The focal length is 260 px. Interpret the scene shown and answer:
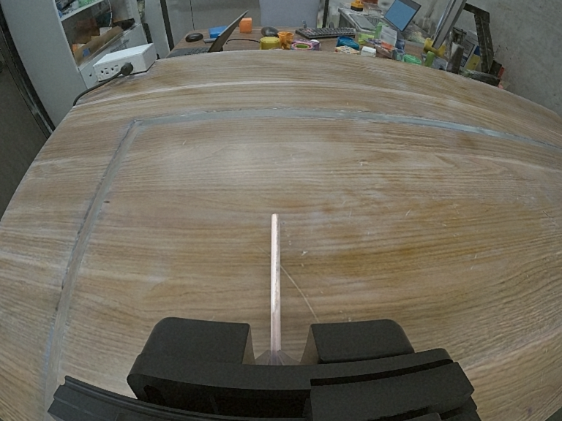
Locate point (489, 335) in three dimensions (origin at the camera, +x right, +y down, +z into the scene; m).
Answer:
(0.207, 0.125, 0.182)

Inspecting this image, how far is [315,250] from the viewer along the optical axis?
0.24 meters

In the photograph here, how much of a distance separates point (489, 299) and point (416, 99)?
363 millimetres

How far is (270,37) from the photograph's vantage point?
32.66 inches

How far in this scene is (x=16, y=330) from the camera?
0.16m

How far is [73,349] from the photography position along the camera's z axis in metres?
0.17

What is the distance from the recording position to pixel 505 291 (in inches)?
8.14

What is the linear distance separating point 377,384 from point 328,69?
527mm

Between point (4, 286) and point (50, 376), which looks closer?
point (50, 376)

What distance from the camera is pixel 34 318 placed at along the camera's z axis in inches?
6.98

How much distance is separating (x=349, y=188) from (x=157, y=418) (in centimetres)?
27.5

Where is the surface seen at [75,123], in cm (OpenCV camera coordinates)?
(-38.7, -16.5, 36.9)

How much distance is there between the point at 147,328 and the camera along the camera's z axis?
191mm

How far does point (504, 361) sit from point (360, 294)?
0.595 feet

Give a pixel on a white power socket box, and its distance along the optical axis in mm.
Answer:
[142, 61], 442 mm

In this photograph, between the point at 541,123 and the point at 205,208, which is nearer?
the point at 205,208

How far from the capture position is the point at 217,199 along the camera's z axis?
270 mm

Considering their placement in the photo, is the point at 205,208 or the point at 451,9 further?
the point at 451,9
